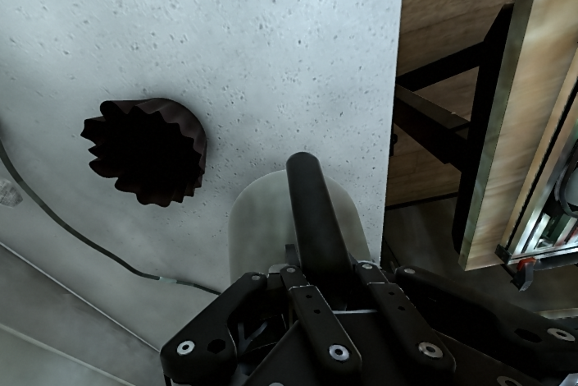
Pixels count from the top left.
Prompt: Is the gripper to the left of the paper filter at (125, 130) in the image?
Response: No.

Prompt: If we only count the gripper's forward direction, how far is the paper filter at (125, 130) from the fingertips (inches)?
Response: 5

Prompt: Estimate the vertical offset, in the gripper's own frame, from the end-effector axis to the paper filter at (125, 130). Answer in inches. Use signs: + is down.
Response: -4

